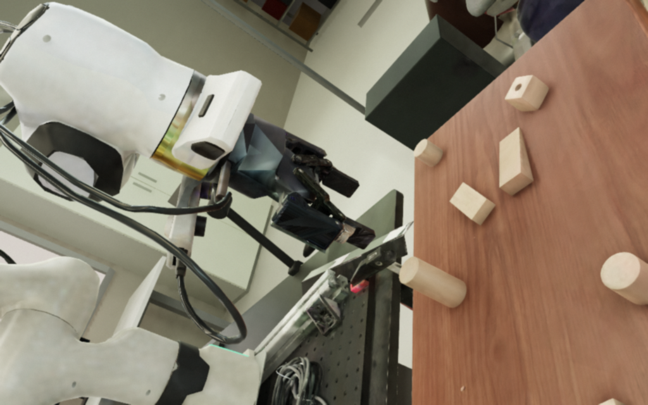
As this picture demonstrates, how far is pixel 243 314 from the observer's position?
1256 mm

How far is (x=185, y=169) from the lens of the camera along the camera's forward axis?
17.09 inches

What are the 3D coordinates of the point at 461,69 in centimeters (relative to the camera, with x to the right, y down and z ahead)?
(51.1, -49.5, 187.4)

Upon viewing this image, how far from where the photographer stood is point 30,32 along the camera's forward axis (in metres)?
0.367

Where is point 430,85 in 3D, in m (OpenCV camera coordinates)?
(0.409, -0.450, 1.933)

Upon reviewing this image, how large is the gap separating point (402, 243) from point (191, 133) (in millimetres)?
422

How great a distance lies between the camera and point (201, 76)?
43.4 centimetres

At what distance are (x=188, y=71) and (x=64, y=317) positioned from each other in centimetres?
48.9

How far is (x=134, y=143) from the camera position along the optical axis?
0.422 metres

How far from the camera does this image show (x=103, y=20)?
0.404 metres

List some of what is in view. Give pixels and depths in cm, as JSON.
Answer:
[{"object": "tall wooden cylinder", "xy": [432, 275], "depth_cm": 52.2}, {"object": "long wooden block", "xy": [510, 171], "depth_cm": 53.5}, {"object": "wooden cube", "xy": [528, 95], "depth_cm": 56.4}, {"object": "coiled grey cable", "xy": [304, 373], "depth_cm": 74.4}]

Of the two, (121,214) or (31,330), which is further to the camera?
(31,330)

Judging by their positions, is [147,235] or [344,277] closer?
[147,235]

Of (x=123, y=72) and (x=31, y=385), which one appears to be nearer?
(x=123, y=72)

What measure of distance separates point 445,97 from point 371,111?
0.296 metres

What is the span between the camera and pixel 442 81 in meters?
1.918

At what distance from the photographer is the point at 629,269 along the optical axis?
0.351m

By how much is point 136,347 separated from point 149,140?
46.3cm
